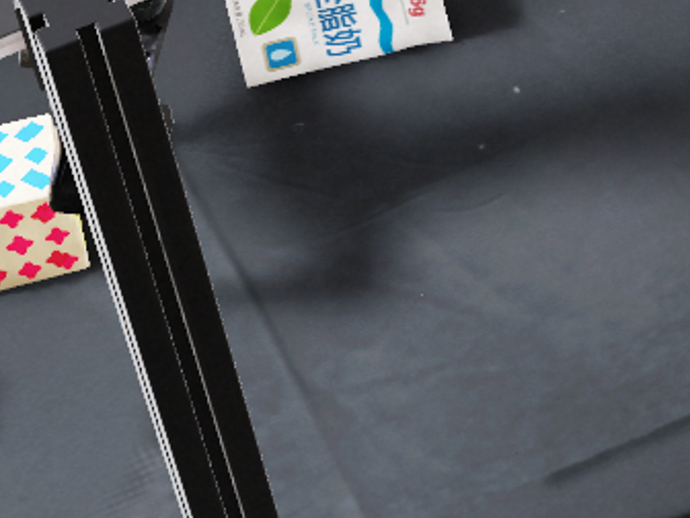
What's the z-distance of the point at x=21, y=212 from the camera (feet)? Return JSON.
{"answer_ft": 5.3}
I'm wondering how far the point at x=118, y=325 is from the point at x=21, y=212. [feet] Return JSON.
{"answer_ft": 0.2}
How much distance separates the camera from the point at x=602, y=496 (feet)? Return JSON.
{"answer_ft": 4.9}
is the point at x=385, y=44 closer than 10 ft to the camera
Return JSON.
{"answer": true}
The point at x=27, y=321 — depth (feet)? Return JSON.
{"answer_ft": 5.4}
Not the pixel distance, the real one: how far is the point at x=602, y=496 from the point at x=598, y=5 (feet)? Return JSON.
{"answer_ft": 1.1}
